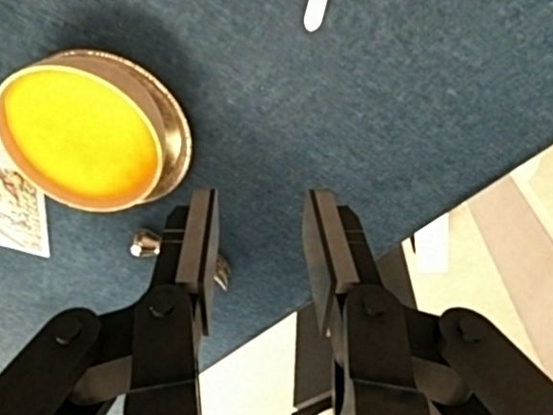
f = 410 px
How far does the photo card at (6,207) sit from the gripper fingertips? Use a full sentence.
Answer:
The separation between the fingertips and the photo card measures 36.9 cm.
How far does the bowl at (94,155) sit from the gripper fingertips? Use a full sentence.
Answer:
The separation between the fingertips and the bowl at (94,155) measures 20.7 cm.
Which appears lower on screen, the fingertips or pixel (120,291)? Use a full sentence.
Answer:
Pixel (120,291) is lower in the picture.
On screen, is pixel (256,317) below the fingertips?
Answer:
Yes.
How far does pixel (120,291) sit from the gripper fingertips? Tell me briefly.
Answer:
The separation between the fingertips and pixel (120,291) measures 38.8 cm.
